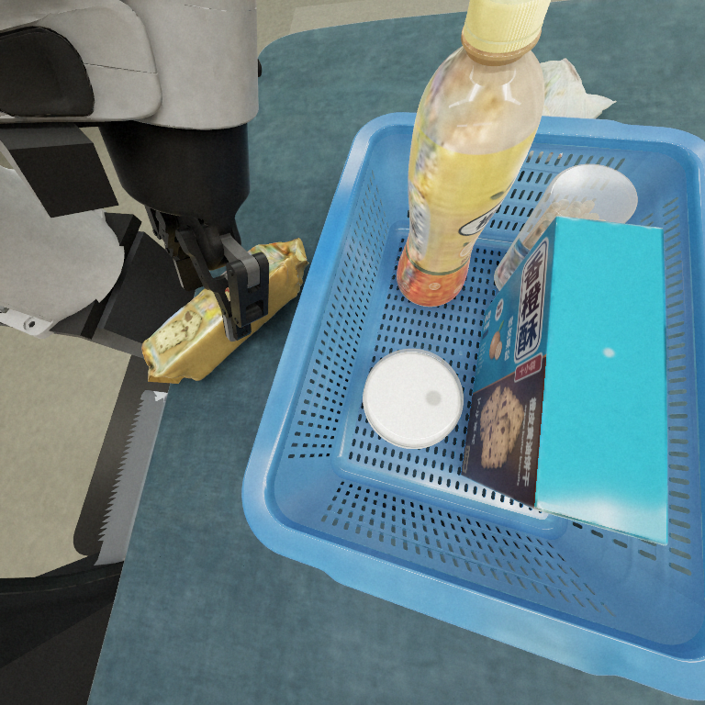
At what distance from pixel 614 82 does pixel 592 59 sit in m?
0.049

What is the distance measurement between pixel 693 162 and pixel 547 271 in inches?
6.57

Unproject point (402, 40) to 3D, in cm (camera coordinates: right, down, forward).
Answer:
(7.5, -46.5, 43.6)

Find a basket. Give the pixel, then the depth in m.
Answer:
(631,640), 0.143 m

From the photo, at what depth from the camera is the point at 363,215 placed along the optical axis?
0.260 metres

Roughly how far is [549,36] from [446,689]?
2.443 feet

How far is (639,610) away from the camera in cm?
16.3

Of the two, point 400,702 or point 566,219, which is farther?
point 400,702

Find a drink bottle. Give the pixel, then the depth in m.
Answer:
(484, 120), 0.134 m

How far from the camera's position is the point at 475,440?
9.42 inches

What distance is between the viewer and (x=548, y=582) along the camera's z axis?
176mm

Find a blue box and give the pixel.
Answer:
[582, 329]

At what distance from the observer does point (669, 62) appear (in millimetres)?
367

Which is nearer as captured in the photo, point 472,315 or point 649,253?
point 649,253

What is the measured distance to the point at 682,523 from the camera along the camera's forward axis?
0.773 feet

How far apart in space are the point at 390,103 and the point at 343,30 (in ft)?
0.599

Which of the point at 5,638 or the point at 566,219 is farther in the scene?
the point at 5,638

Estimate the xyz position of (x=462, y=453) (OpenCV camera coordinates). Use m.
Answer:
(0.101, 0.093, 0.269)

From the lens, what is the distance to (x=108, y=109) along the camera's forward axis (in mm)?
118

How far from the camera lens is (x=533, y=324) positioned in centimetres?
17.2
